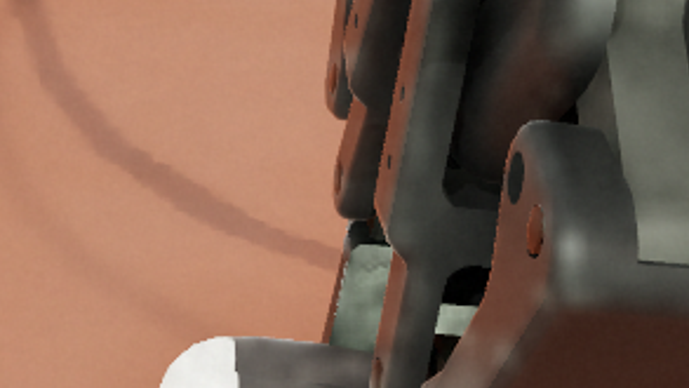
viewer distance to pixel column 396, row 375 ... 23.7 cm
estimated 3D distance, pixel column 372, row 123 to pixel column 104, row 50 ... 15.3 cm
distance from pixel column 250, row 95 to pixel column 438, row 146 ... 18.2 cm
